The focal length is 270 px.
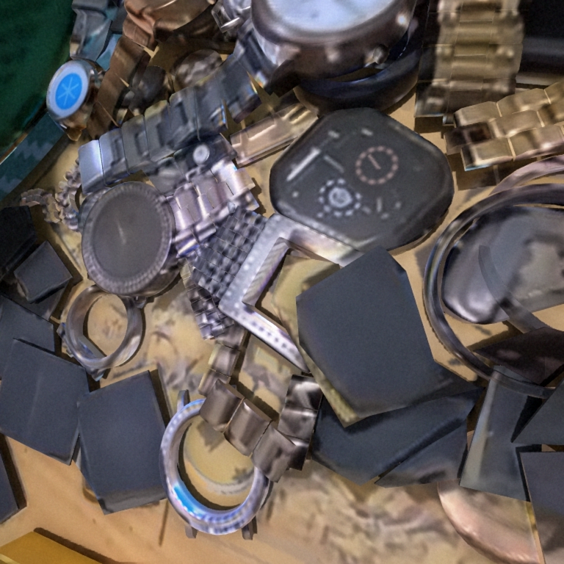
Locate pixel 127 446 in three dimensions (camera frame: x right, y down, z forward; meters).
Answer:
(-0.054, 0.057, 0.095)

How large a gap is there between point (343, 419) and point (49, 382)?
0.114 metres

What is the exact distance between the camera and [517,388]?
6.0 cm

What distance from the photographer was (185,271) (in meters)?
0.096

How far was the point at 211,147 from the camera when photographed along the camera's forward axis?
9.8cm

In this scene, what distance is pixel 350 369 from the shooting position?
66mm

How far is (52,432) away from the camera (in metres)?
0.104

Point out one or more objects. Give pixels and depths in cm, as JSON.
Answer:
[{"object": "dark square sheet", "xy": [130, 450], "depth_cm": 9.4}, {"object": "grey-faced metal watch", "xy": [146, 222], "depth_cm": 9.7}, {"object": "large white-faced watch", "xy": [355, 26], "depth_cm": 7.0}, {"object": "gold watch", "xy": [534, 113], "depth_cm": 6.7}, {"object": "turquoise watch", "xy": [78, 87], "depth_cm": 11.9}]

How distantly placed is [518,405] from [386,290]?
0.134ft

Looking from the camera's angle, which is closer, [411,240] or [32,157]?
[411,240]

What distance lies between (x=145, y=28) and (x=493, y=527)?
0.187m

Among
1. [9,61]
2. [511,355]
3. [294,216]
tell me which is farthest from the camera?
[9,61]

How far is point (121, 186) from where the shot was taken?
0.337ft

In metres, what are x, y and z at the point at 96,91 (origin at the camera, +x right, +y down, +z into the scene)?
(-0.080, -0.083, 0.118)

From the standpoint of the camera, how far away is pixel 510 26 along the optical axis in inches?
2.78

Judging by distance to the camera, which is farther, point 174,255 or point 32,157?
point 32,157

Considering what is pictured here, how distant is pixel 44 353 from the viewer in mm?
110

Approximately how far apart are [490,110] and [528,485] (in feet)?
0.296
